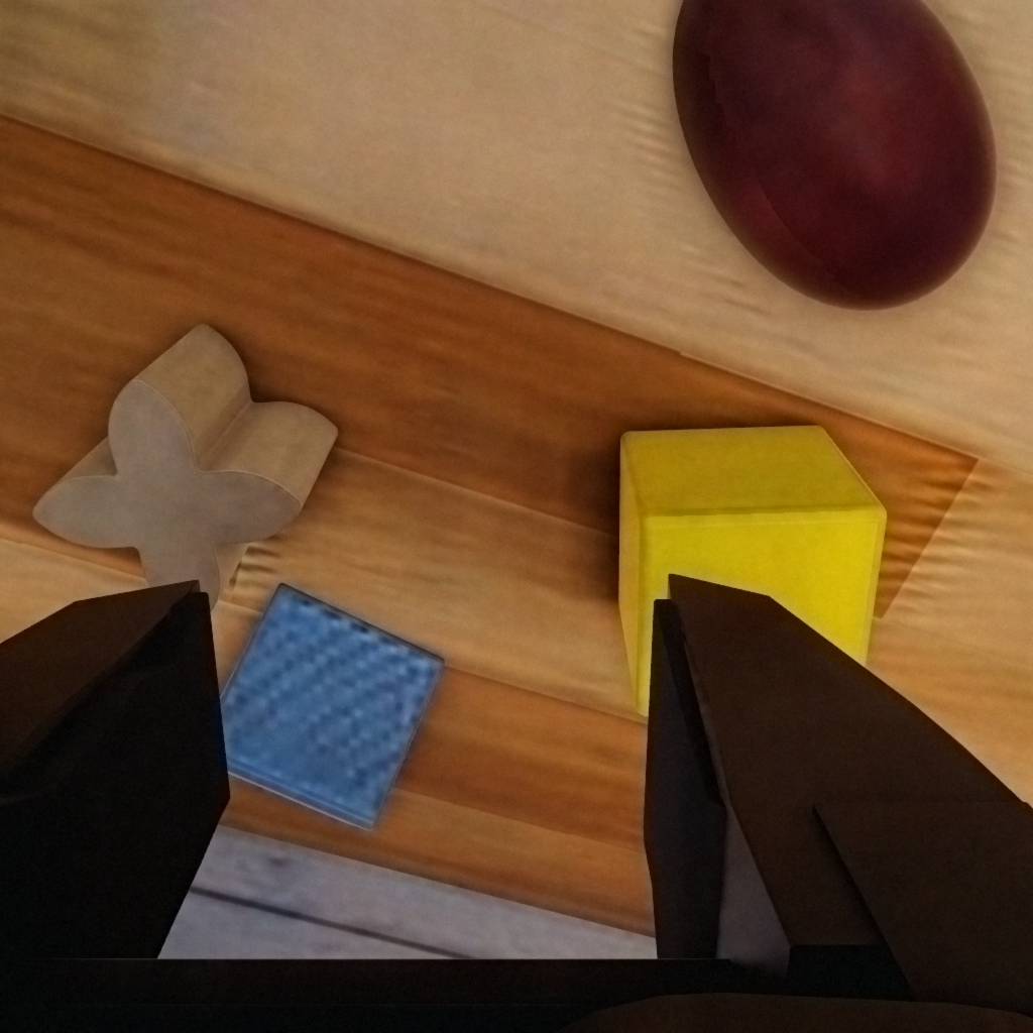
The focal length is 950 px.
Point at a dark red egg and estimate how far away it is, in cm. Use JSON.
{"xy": [877, 119], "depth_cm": 10.4}
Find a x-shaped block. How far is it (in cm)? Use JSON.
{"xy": [163, 474], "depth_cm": 11.3}
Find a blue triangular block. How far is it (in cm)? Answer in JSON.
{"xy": [321, 729], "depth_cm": 14.5}
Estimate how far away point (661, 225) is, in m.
0.12
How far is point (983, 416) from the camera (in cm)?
13.6
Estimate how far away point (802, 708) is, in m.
0.06
